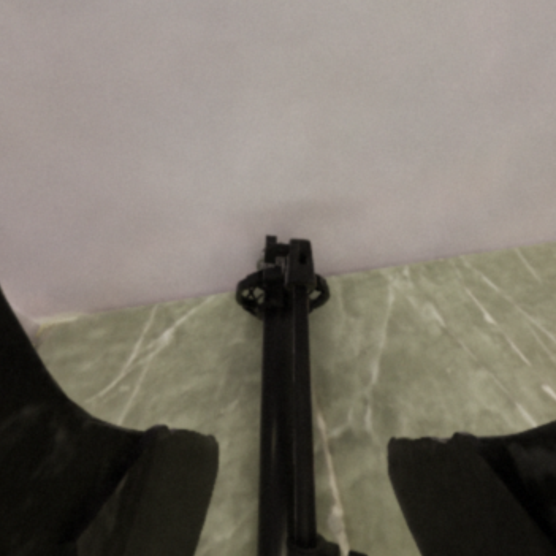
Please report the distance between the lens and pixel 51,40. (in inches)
4.7

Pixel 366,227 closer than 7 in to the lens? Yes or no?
No.

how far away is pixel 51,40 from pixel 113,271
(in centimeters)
20.5

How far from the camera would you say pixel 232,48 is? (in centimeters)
12.9

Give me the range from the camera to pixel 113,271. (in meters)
0.273

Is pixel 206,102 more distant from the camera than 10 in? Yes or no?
No.

